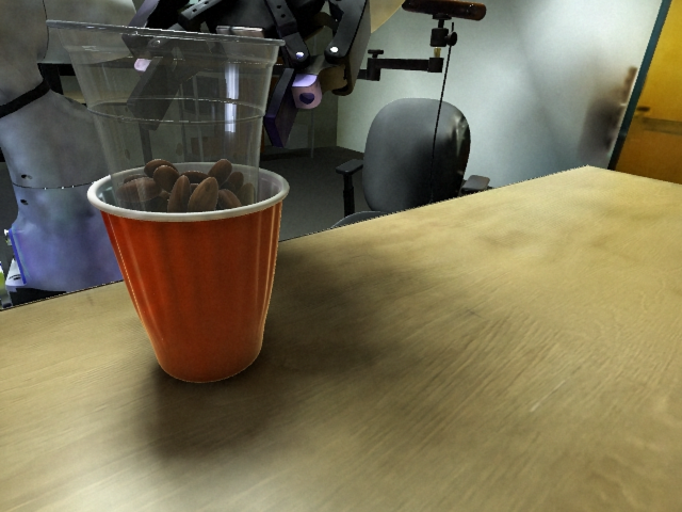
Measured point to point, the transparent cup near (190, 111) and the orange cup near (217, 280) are 3.1 in apart.
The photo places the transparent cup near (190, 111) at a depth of 6.6 in.
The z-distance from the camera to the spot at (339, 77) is 9.0 in.
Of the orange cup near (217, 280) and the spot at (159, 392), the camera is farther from the spot at (159, 392).
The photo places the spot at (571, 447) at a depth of 8.3 in.
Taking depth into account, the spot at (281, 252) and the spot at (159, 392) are 7.8 in apart.
